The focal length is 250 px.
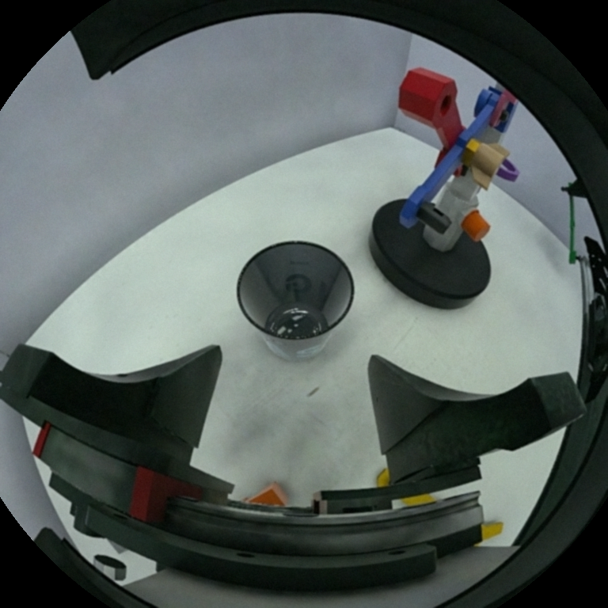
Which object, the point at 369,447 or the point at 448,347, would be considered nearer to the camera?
the point at 369,447

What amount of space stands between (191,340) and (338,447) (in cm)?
19.2

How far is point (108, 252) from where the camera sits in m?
0.328

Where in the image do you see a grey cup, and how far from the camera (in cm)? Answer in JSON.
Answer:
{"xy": [291, 330], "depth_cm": 26.3}

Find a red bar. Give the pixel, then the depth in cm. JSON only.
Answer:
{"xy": [434, 96], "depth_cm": 7.3}

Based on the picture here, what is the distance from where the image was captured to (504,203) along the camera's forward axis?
1.443 ft

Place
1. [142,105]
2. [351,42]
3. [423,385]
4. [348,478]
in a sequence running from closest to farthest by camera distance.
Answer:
[423,385], [348,478], [142,105], [351,42]

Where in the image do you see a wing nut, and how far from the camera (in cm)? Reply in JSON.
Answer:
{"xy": [491, 159], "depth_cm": 11.2}

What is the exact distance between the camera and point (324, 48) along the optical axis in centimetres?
30.8

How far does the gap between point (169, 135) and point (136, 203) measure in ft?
0.400

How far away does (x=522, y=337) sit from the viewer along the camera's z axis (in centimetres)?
26.2

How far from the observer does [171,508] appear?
0.025 meters

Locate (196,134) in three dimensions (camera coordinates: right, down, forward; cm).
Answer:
(-17.5, -27.6, 31.3)

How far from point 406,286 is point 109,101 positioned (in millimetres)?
462

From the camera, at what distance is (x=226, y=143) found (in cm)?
36.4

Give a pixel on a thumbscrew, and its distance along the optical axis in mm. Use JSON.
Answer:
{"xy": [473, 225], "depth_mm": 222}

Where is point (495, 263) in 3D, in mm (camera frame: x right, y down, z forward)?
(327, -70, 331)

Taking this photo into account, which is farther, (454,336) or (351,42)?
(351,42)

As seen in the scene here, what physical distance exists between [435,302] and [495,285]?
5.97 inches

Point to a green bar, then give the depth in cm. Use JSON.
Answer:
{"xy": [571, 252], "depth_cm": 27.7}

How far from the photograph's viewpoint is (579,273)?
344mm

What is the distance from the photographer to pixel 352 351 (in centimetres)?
25.6

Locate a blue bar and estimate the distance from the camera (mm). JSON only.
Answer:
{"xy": [428, 214], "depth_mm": 131}
